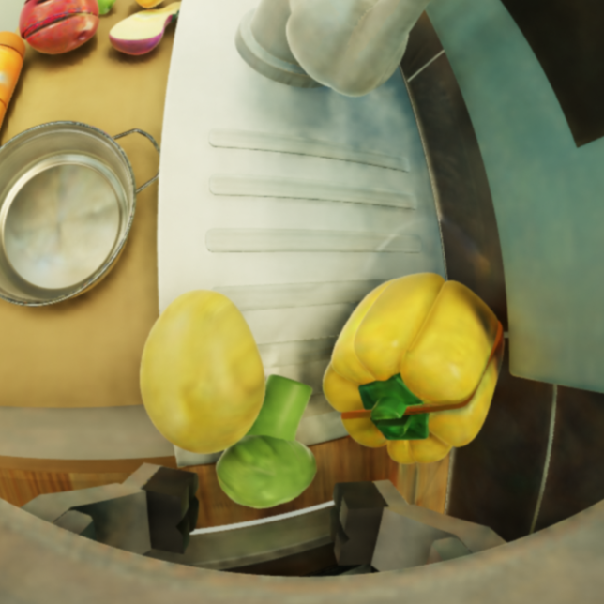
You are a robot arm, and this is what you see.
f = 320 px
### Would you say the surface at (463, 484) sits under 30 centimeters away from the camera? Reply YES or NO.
YES

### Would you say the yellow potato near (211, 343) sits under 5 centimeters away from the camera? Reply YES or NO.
NO

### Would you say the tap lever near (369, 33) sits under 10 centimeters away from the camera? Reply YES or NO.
YES

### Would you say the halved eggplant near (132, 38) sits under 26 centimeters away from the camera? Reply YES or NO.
YES

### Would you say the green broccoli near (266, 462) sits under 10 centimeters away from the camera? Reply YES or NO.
YES

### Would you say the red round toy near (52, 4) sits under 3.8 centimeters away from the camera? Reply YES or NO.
NO

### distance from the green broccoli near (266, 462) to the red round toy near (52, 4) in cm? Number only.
25.8

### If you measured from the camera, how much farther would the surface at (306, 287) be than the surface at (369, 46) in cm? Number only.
4.5

